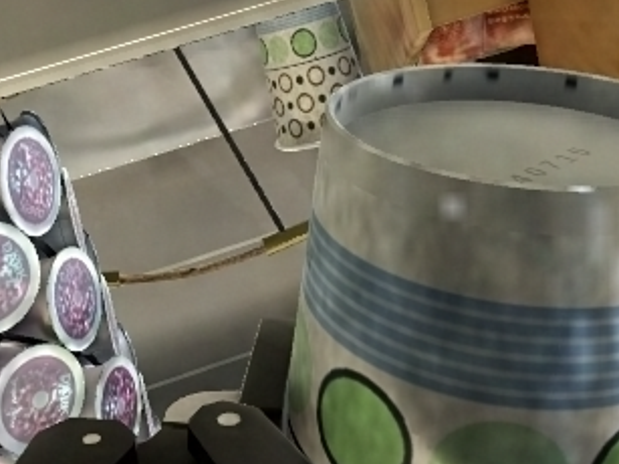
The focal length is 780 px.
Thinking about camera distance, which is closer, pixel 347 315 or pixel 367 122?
pixel 347 315

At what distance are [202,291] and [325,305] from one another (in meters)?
0.596

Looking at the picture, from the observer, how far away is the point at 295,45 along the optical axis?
22.45 inches

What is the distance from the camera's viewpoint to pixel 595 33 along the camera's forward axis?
404 millimetres

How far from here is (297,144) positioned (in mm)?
594

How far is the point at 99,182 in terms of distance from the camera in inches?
26.01

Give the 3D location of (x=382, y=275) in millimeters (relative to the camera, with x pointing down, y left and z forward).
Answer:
(6, -10, 105)

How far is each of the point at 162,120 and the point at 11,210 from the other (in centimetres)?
30.3

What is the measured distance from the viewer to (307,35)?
0.568 metres

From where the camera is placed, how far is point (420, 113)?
13.9 centimetres

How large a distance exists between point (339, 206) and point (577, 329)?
36 mm

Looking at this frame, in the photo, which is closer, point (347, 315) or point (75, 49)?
point (75, 49)

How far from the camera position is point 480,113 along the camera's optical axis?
0.140 meters

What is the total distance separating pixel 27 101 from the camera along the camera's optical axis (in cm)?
62.1

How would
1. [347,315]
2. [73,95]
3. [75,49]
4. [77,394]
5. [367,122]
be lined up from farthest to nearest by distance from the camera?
1. [73,95]
2. [77,394]
3. [367,122]
4. [347,315]
5. [75,49]

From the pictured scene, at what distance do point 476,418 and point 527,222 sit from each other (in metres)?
0.028

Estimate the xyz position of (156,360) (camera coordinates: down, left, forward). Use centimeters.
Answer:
(11.6, 13.9, 71.3)

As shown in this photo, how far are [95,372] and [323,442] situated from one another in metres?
0.301

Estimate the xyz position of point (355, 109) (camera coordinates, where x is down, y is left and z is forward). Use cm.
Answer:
(-2.1, -0.8, 13.5)

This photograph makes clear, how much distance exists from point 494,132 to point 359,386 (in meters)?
0.049

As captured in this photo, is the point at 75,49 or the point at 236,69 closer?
the point at 75,49

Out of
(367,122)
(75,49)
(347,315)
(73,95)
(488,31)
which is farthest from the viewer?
(73,95)

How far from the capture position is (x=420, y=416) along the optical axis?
107 millimetres
